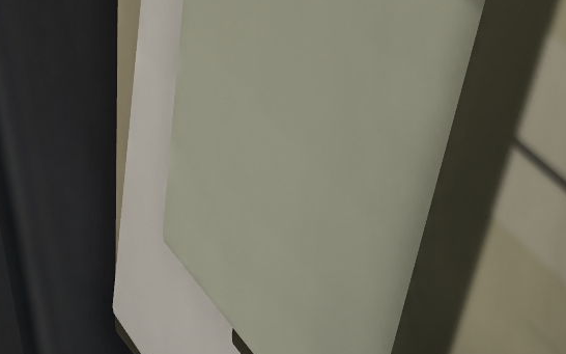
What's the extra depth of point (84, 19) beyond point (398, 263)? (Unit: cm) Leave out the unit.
11.1
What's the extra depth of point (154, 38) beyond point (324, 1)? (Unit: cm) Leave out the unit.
5.9
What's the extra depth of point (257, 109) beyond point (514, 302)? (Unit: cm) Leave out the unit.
4.2
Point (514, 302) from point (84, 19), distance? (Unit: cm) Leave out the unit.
15.7
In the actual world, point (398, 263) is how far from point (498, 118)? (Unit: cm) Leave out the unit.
3.3
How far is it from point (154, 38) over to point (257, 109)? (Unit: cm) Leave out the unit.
4.5
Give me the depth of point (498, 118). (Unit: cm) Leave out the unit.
12.0
